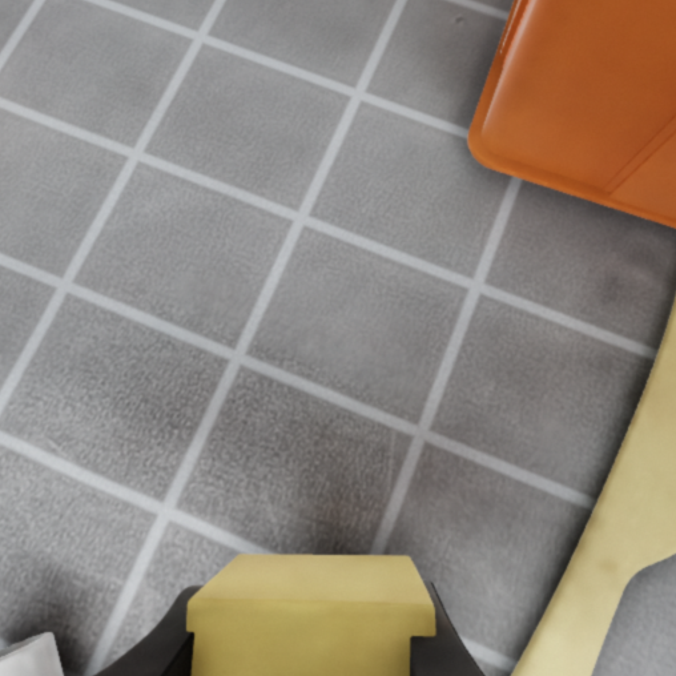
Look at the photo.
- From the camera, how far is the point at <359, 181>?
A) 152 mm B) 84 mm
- A
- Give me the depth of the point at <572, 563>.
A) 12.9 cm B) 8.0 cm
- A
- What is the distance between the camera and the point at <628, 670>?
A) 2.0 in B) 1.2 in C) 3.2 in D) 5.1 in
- D
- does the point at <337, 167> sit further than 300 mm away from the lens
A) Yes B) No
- B
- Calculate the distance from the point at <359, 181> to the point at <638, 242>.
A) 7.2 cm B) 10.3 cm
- A
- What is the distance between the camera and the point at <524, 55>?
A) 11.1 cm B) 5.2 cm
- A
